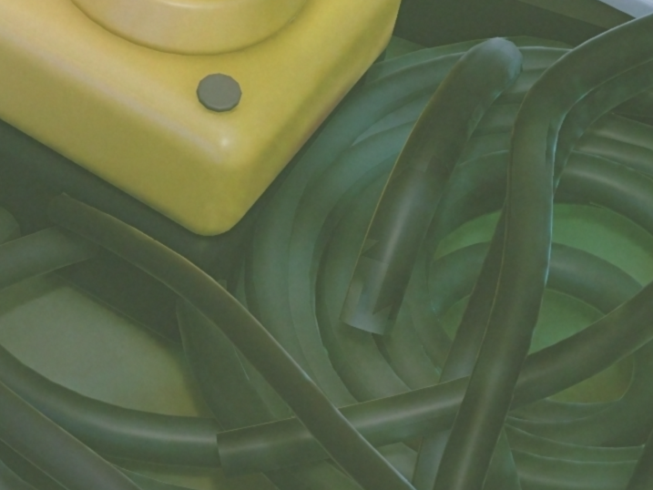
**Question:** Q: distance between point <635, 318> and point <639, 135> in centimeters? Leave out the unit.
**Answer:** 8.4

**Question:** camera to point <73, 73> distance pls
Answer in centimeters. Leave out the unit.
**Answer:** 63.8

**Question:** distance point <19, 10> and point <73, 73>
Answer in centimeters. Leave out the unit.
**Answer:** 1.7

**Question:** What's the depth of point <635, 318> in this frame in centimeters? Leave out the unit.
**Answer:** 62.0

